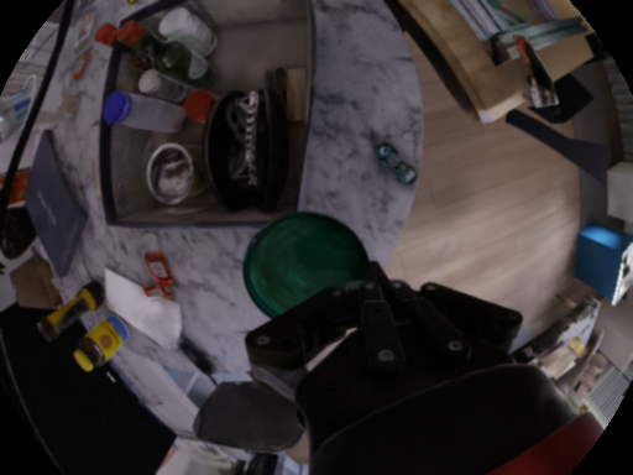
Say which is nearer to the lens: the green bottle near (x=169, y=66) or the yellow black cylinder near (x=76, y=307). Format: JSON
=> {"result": "green bottle"}
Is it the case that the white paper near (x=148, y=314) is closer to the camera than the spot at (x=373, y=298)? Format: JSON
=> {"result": false}
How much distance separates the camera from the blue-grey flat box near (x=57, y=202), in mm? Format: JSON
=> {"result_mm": 326}
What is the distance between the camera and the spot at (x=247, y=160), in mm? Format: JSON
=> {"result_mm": 285}
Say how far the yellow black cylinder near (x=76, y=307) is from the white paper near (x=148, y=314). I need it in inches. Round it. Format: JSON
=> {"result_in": 7}
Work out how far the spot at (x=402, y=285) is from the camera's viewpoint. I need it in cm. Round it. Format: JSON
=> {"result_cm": 12}
